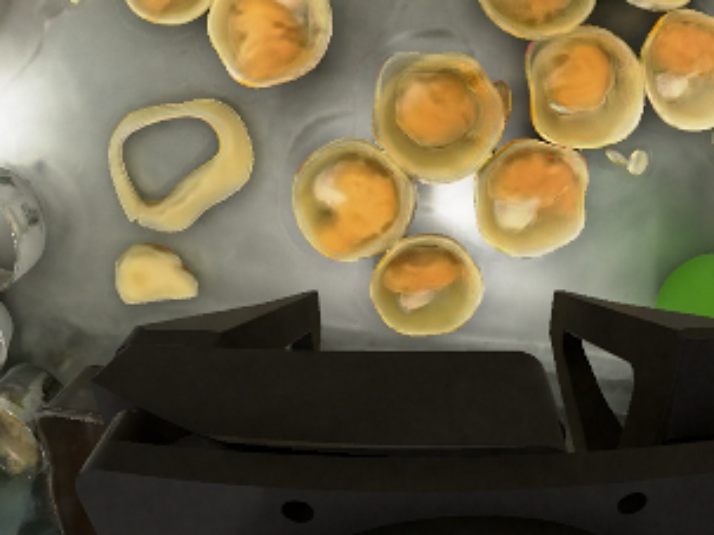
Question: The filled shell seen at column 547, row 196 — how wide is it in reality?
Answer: 4.9 cm.

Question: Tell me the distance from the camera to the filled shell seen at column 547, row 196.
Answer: 24.6 cm.

